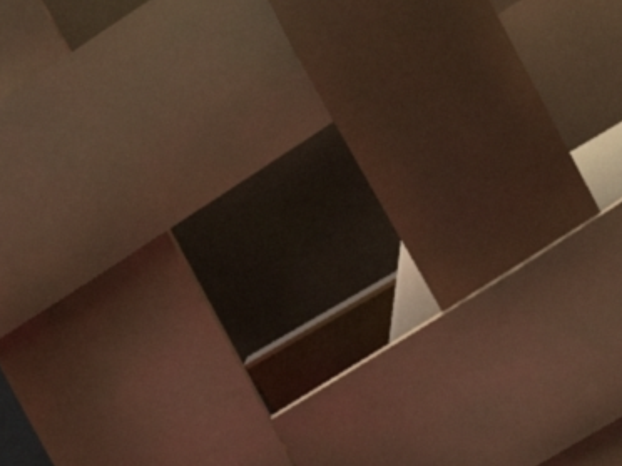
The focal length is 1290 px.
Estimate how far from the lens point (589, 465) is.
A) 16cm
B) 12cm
B
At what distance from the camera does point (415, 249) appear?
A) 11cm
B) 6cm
A
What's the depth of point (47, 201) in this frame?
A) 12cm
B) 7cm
A
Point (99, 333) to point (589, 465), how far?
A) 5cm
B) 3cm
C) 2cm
A
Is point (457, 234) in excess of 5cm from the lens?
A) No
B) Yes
B
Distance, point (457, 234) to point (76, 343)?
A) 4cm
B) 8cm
A
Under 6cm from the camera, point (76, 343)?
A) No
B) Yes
A
